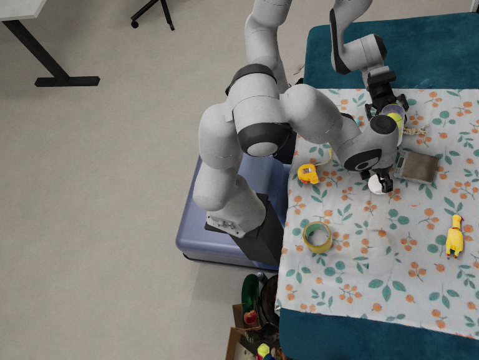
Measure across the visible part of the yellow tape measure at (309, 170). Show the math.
Real size ≈ 7.0 cm
Edges: (309, 163), (309, 182)
Apparent size = 182 - 163 = 19 px
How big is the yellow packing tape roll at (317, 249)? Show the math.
Real size ≈ 10.4 cm
Edges: (314, 221), (320, 253)
Apparent size = √((320 - 314)² + (253 - 221)²) = 33 px
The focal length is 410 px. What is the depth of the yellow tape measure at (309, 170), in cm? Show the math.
Distance from the camera = focal length · real size / apparent size = 410 · 7.0 / 19 = 151.1 cm
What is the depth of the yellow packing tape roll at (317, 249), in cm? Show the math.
Distance from the camera = focal length · real size / apparent size = 410 · 10.4 / 33 = 129.2 cm
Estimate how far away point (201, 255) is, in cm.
199.1
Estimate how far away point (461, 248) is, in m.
1.234
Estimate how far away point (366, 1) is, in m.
1.203
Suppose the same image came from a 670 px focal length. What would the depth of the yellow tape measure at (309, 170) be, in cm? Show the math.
Distance from the camera = focal length · real size / apparent size = 670 · 7.0 / 19 = 246.8 cm
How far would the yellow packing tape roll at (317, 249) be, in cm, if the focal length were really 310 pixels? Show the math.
Distance from the camera = focal length · real size / apparent size = 310 · 10.4 / 33 = 97.7 cm
